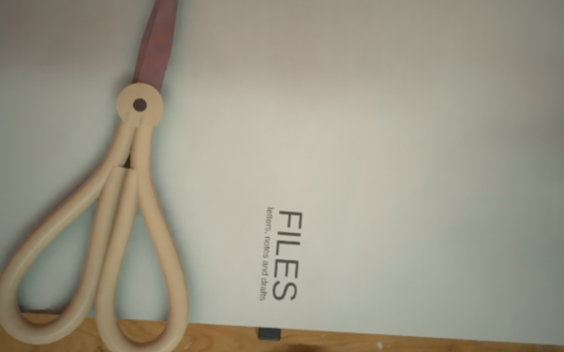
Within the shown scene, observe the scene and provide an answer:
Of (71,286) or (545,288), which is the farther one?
(545,288)

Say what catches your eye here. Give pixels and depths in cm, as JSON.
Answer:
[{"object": "beige handled scissors", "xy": [108, 179], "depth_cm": 22.0}]

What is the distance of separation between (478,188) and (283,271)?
4.00 inches

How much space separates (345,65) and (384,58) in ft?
0.07

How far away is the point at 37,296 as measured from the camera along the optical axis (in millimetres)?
221

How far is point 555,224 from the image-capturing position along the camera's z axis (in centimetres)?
25.2

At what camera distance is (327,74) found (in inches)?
9.61

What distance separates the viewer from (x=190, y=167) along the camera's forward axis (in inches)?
9.18

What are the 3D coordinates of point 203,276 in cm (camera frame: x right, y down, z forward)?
(-3.5, 4.5, 23.0)

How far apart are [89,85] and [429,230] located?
0.558 ft

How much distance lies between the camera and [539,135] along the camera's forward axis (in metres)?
0.25

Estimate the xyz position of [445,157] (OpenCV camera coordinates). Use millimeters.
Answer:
(78, -9, 248)

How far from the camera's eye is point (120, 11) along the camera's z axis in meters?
0.23

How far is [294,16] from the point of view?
0.802 ft

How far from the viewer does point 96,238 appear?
0.714ft

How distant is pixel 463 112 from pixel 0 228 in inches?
8.58

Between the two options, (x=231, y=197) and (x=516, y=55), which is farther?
(x=516, y=55)

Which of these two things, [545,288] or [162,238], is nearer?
[162,238]
